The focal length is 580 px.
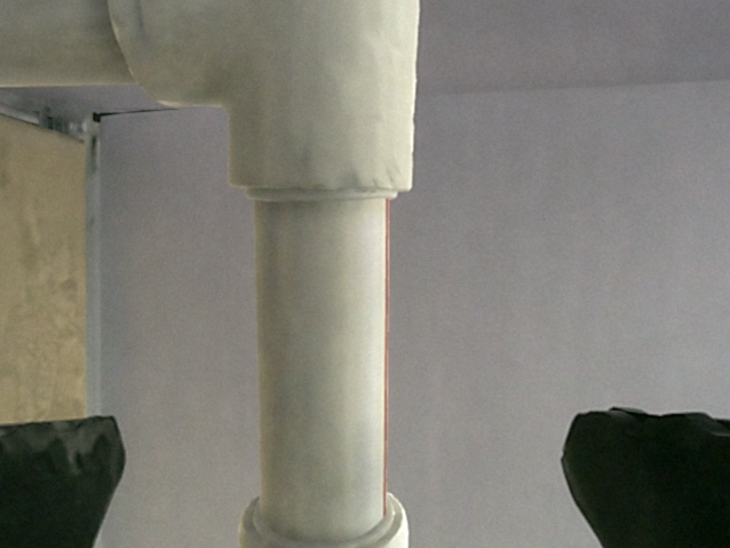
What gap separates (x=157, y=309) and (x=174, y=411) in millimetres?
115

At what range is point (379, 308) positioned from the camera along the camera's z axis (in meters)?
0.103

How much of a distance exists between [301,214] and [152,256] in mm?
582

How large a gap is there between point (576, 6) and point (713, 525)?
37.4cm

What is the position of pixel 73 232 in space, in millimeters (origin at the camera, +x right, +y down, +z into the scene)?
(-297, -42, 582)

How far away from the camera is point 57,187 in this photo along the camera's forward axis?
559 millimetres

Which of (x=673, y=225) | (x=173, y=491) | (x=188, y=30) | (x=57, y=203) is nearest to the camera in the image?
(x=188, y=30)

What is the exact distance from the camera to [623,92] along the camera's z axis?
53.0 centimetres

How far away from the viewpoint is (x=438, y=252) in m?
0.568

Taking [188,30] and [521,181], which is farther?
[521,181]

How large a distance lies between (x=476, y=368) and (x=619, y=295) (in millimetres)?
148

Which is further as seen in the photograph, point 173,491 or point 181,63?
point 173,491

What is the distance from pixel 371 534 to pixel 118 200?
2.017ft

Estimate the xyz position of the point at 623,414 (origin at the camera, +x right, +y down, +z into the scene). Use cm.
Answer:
(4.0, 2.2, 9.1)

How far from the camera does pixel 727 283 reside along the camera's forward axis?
0.518 m

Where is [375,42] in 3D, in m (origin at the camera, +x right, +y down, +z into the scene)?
(0.002, -0.036, 0.091)

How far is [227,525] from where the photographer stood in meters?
0.626

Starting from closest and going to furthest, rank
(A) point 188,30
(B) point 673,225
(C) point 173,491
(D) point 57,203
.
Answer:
(A) point 188,30 → (B) point 673,225 → (D) point 57,203 → (C) point 173,491

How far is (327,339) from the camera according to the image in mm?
98

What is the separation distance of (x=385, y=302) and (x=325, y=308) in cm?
1.3

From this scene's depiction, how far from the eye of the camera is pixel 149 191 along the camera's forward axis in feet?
2.069

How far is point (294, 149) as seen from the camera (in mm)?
90
